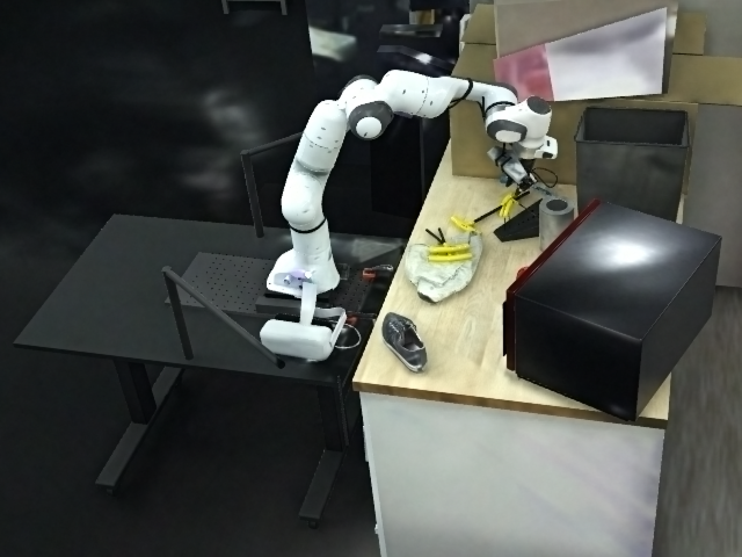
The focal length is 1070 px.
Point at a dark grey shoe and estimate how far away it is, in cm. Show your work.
Pixel: (394, 325)
Endpoints: (394, 354), (416, 332)
Apparent size = √((416 − 394)² + (354 − 332)²) = 31 px
Actual size ≈ 8.5 cm
Depth = focal length × actual size ÷ apparent size = 1070 × 8.5 ÷ 31 = 293.4 cm
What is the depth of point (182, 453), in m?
3.86
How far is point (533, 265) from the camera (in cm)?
268.1
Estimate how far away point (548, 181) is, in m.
3.48
